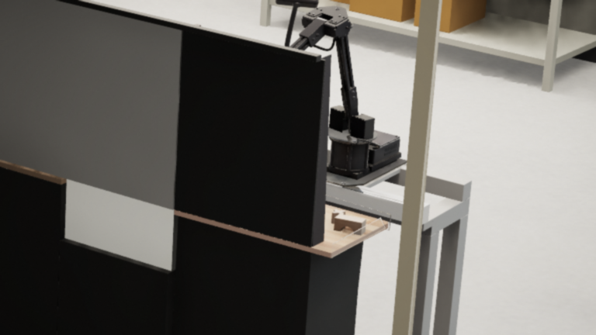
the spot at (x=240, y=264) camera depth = 4.34 m.
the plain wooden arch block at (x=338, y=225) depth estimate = 4.33 m.
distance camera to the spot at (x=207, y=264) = 4.39 m.
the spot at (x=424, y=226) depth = 4.49 m.
